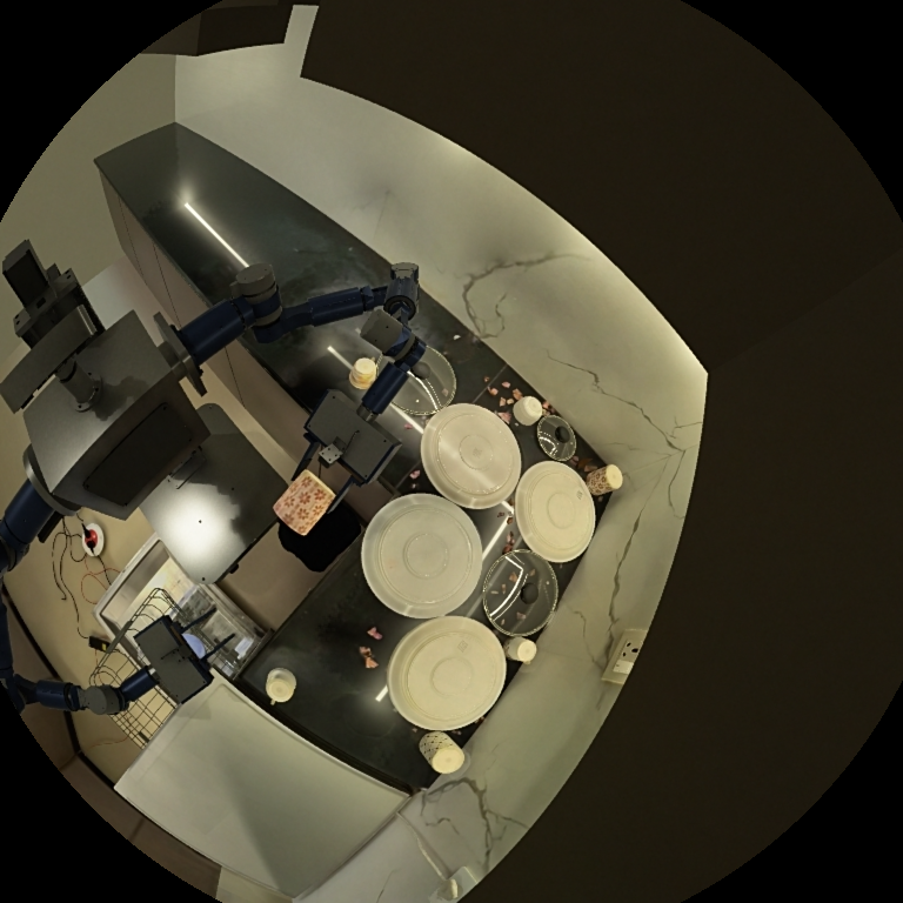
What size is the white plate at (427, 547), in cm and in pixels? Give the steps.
Physical span ≈ 30.4 cm
Opposite edges: (421, 493), (421, 618)
Span in the image = 618 - 493 = 125 px
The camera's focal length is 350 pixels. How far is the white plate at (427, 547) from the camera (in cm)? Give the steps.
Distance from the camera = focal length * physical span / span in the image = 350 * 30.4 / 125 = 85.1 cm
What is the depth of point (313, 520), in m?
0.581
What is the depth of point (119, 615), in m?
0.866
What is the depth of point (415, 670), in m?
0.690
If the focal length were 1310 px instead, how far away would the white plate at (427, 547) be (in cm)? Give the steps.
Distance from the camera = focal length * physical span / span in the image = 1310 * 30.4 / 125 = 318.6 cm
